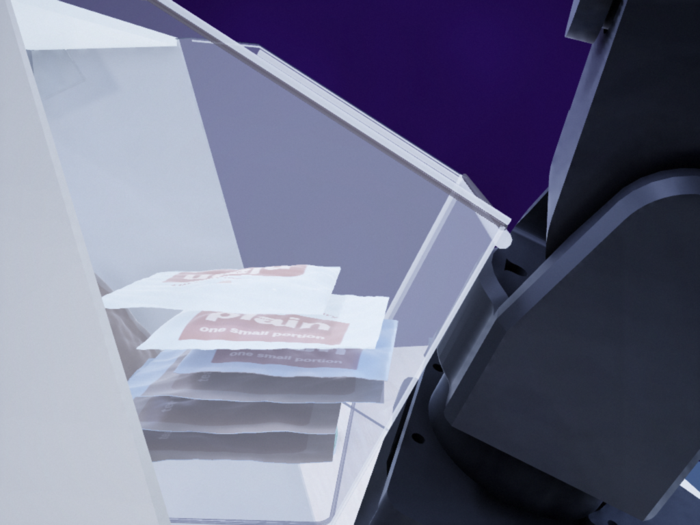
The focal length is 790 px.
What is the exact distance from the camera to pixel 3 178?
16.8 cm

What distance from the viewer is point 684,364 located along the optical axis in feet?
0.566

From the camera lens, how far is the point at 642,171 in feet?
0.553

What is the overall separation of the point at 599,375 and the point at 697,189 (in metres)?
0.047

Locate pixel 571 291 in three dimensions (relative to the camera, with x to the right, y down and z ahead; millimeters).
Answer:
(49, 6, 172)

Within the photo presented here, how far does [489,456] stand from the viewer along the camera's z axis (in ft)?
0.678

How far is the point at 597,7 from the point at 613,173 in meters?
0.036

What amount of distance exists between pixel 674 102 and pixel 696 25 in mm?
15

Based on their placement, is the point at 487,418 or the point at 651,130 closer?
the point at 651,130

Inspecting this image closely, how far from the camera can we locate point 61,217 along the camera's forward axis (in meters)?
0.168

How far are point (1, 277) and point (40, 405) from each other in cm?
3.0

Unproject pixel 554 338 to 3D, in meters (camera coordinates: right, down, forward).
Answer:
(0.046, 0.017, 0.178)

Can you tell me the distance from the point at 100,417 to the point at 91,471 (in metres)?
0.013

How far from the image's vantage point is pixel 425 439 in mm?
218

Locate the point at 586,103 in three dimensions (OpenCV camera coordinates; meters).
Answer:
(0.053, -0.036, 0.178)

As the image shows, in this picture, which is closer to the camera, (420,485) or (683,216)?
(683,216)

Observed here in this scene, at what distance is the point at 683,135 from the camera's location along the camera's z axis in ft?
0.538

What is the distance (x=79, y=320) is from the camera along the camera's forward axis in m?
0.172

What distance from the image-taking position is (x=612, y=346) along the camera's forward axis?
175 mm

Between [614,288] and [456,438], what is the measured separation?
0.067 meters
